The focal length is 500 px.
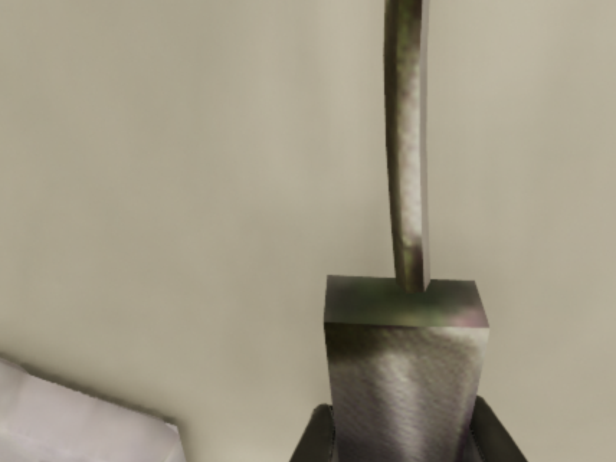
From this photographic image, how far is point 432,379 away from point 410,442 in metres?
0.019

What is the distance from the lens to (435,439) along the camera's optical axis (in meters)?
0.084

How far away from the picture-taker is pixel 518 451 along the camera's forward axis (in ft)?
0.240

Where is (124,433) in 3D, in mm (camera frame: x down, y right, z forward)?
(66, -61, 146)

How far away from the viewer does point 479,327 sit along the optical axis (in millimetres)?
68

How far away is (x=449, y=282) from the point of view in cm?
7.8

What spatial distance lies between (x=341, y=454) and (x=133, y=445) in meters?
0.086

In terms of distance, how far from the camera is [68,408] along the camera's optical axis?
14.7cm

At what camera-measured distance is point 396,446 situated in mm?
87

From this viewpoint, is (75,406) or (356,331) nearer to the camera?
(356,331)

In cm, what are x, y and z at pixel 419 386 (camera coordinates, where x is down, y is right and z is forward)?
(2.5, 1.8, 7.6)

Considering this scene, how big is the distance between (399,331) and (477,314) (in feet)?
0.039

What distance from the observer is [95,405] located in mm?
150

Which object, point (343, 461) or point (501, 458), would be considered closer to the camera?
point (501, 458)

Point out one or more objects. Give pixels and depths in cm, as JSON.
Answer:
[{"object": "white packet", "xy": [117, 452], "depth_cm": 14.1}, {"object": "grey block", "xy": [410, 341], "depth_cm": 7.1}]

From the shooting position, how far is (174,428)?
15.3 cm

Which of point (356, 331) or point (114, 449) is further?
point (114, 449)

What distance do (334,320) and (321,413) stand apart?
32 mm
